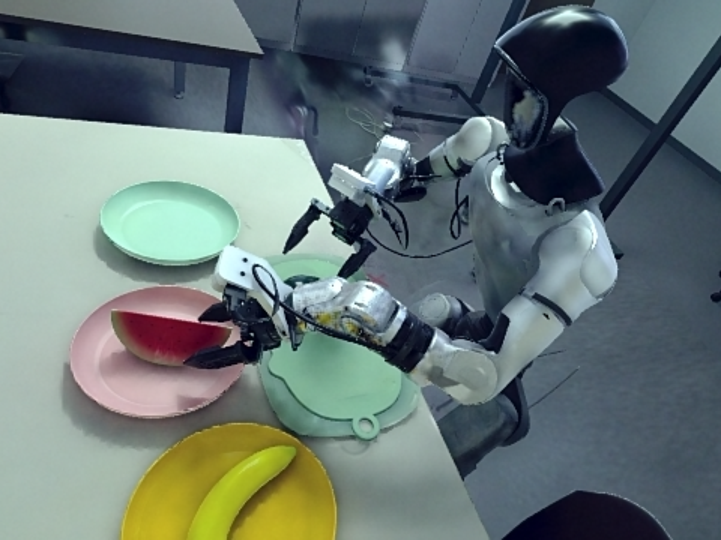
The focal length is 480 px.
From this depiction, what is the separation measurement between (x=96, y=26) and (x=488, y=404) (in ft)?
4.238

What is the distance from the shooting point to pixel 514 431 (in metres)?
0.801

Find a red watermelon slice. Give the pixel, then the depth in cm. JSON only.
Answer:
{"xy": [149, 329], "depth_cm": 57.9}

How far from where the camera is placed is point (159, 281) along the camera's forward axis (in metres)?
0.701

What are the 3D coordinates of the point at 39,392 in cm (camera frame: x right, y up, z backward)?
(-34.2, -13.2, -54.9)

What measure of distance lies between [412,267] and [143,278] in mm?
1501

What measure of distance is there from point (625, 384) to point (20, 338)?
6.681 ft

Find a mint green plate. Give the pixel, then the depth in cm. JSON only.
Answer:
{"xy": [173, 207], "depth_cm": 81.2}

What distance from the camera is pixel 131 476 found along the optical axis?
0.509 meters

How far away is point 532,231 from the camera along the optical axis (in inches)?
22.57

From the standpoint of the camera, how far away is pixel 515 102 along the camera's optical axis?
1.793 ft

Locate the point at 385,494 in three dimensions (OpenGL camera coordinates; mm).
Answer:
(30, -260, -557)

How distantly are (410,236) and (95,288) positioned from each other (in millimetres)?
1720

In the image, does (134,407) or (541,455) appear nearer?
(134,407)

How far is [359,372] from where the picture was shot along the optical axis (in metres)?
0.664

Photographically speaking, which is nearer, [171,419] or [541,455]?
[171,419]

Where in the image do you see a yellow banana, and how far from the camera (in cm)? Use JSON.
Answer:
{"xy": [253, 471], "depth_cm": 50.2}

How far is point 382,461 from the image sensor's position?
58.5 cm

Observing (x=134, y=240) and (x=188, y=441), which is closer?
(x=188, y=441)

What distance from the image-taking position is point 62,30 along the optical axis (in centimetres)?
125.3
